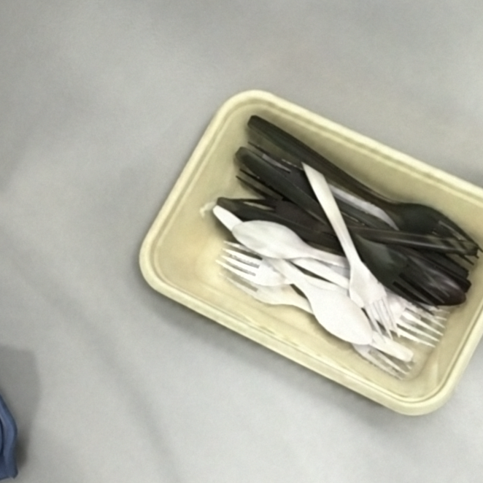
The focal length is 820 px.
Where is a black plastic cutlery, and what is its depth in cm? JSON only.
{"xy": [419, 213], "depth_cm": 55.4}
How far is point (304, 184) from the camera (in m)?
0.57
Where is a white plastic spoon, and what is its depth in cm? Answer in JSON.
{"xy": [333, 316], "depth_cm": 54.4}
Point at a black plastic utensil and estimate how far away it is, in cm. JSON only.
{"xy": [331, 243], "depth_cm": 56.2}
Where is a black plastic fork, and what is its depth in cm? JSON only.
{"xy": [377, 259], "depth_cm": 54.8}
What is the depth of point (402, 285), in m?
0.54
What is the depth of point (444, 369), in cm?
51.8
